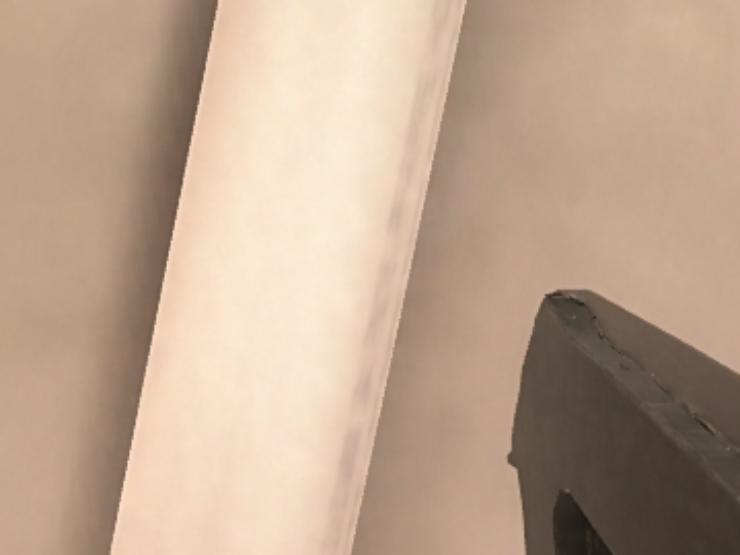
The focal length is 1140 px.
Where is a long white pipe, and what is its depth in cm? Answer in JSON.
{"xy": [229, 387], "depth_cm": 13.6}
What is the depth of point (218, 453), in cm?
13.6
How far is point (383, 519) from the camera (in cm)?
17.3
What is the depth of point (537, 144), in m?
0.172
